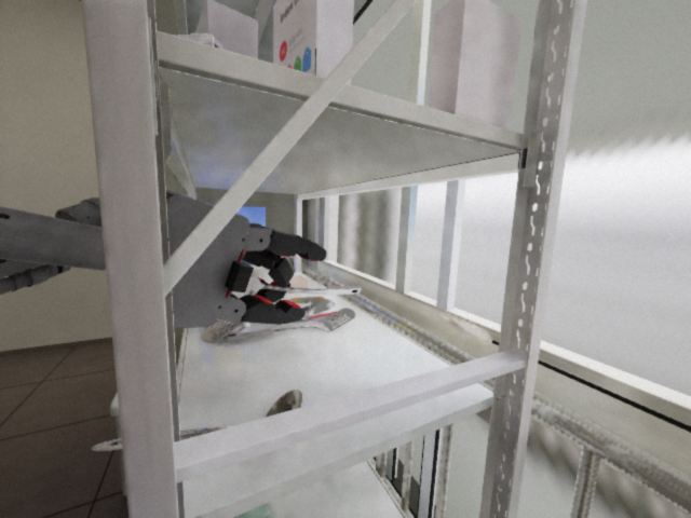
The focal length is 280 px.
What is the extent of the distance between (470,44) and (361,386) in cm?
51.9

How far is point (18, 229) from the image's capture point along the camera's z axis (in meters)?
0.250

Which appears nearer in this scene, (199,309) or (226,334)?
(199,309)

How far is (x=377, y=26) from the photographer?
231 mm

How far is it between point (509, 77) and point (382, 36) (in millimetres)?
244

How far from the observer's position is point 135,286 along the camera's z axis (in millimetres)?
174

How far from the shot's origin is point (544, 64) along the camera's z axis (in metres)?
0.396

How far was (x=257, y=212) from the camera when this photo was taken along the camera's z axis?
1.085 m

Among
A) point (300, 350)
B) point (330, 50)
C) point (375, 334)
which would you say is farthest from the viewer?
point (375, 334)

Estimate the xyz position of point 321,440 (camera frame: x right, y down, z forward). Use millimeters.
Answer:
(-32, 238, 360)

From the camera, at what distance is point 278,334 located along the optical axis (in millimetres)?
680

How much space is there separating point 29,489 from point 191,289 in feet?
5.640

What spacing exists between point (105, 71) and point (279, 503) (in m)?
0.965

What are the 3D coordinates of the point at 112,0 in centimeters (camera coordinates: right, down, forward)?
(-12.8, -14.2, 15.2)

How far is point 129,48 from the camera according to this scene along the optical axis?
0.158m

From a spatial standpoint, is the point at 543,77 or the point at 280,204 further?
the point at 280,204

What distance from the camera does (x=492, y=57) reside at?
35.7 cm
